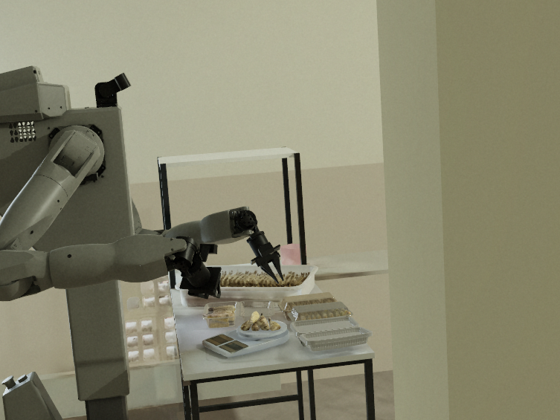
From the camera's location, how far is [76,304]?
2504 mm

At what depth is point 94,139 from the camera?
2396 mm

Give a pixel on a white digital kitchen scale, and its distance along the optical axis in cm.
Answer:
(221,346), 237.3 cm

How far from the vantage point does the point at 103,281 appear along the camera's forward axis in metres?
2.04

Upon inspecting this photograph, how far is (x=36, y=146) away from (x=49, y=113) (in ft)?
0.36

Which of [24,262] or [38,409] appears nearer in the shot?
[24,262]

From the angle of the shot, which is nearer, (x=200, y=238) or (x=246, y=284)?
(x=200, y=238)

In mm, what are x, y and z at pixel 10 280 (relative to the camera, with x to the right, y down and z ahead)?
(-643, 168, 1988)

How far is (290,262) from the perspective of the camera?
3344 millimetres

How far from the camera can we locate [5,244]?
2.06m

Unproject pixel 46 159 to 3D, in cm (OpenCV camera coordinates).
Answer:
(-62.3, -13.5, 222.5)

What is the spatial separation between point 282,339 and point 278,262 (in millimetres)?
278

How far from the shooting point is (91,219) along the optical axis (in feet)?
8.12

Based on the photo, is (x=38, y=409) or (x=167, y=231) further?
(x=167, y=231)

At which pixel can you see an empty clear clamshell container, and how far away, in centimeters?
[342, 326], 242.6 centimeters

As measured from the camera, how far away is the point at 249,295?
9.119 feet

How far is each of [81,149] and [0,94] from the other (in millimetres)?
302

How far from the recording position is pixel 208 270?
2.16 meters

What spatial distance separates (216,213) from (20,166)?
613 mm
